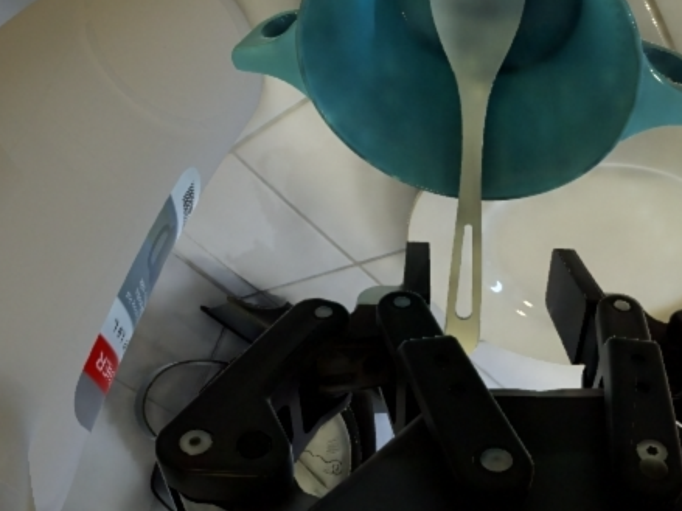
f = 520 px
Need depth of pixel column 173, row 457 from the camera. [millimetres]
about 78 millimetres
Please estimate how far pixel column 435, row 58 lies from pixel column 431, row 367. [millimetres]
about 139 millimetres
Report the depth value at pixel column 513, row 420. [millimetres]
about 87 millimetres
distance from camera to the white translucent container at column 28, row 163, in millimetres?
about 128 millimetres
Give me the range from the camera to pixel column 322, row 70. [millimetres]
about 154 millimetres
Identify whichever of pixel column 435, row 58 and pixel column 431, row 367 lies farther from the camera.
pixel column 435, row 58
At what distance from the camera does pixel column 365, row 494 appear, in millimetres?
about 74 millimetres
